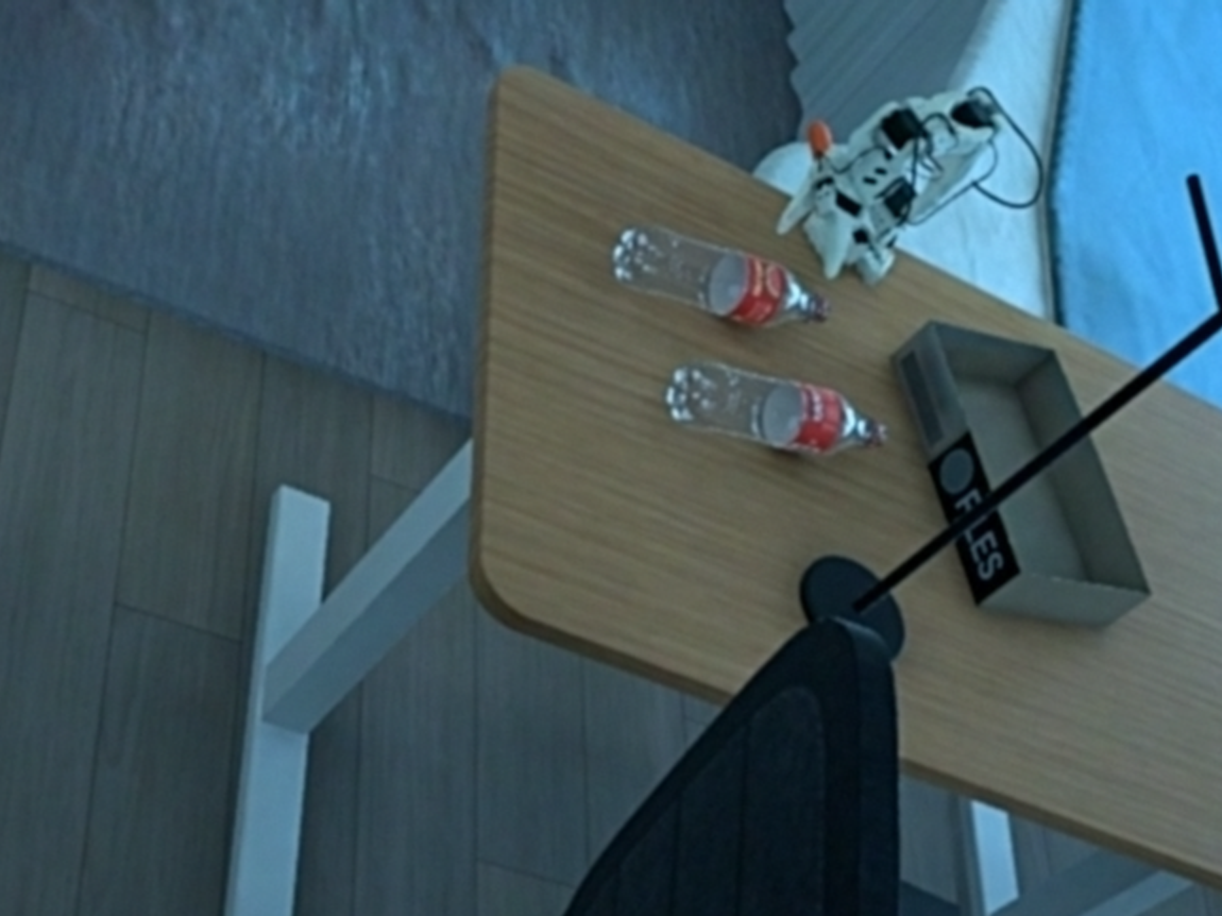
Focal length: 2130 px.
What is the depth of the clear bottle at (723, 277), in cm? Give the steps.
Real size ≈ 6.2 cm
Edges: (713, 311), (731, 251)
Size in the image = √((731 − 713)² + (311 − 251)²) = 63 px
Depth = focal length × real size / size in the image = 2130 × 6.2 / 63 = 209.6 cm
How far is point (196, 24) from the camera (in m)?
3.10
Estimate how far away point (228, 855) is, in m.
2.40
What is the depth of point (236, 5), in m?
3.18
